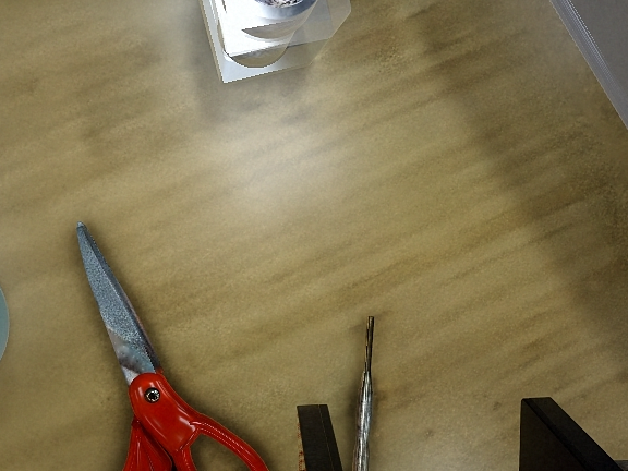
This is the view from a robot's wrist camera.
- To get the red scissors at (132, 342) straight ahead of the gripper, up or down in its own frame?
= down
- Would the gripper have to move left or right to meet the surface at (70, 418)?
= left
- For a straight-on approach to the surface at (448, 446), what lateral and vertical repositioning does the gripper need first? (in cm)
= right by 4.0 and down by 6.0
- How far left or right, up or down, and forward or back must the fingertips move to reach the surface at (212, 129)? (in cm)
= left by 5.7, up by 7.0 and forward by 12.6
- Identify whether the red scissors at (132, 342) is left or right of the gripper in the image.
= left
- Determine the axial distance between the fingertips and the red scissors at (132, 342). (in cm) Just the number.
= 10.5
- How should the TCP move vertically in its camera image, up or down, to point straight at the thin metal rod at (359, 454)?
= down
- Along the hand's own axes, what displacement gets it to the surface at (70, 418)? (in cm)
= left by 11.2, down by 4.2 and forward by 10.6
